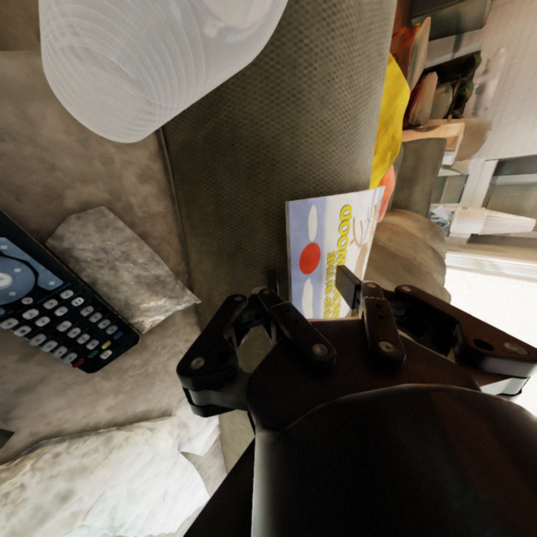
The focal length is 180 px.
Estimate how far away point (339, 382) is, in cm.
6.4
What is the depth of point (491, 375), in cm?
7.0
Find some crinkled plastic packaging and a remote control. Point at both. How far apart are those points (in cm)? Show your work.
Crinkled plastic packaging: pixel (131, 262), depth ≈ 15.9 cm
Remote control: pixel (31, 299), depth ≈ 11.9 cm
Gap across the image ≈ 4.2 cm
Depth gap = 15.9 - 11.9 = 4.0 cm
Distance = √(gap across the image² + depth gap²) = √(4.2² + 4.0²) = 5.8 cm
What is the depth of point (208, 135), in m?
0.14
